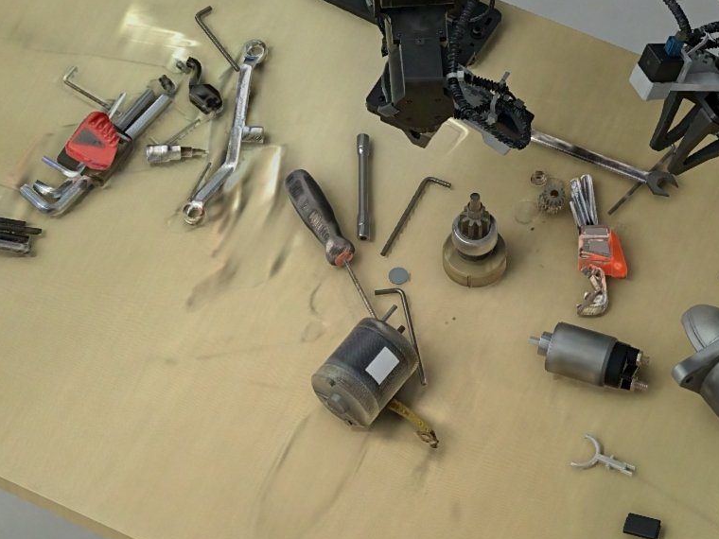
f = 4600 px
Depth estimate for the point at [35, 364], please. I need it in m. Answer in a sentence.

The point at [35, 364] lies at roughly 4.35 m from the camera.

distance camera the solenoid switch at [615, 367]
I need it in m. Answer in a sentence.

The solenoid switch at [615, 367] sits 4.29 m from the camera.

Looking at this photo, what's the depth of the point at [113, 64] (m)? Answer in a sentence.

The distance between the lens and the point at [113, 64] is 4.54 m.

What's the depth to the point at [642, 320] (m)? Answer in a sentence.

The distance between the camera and the point at [642, 320] comes out to 4.37 m.

Along the viewing direction, how far away is the point at [22, 134] (m)? Answer in a sentence.

Along the camera's viewing axis, the point at [22, 134] is 4.50 m out.

If I'm looking through this camera, how far away is the point at [507, 281] (m)? Answer in a sentence.

The z-distance from the camera to the point at [507, 281] is 4.40 m.

the depth at the point at [324, 121] (m)? Answer in a sentence.

In camera coordinates, the point at [324, 121] has a depth of 4.50 m.

What is the direct line distance between the point at [22, 134] and the solenoid switch at [615, 367] (m)? Answer in a sentence.

Taking depth into account, the point at [22, 134] and the solenoid switch at [615, 367] are 0.64 m apart.

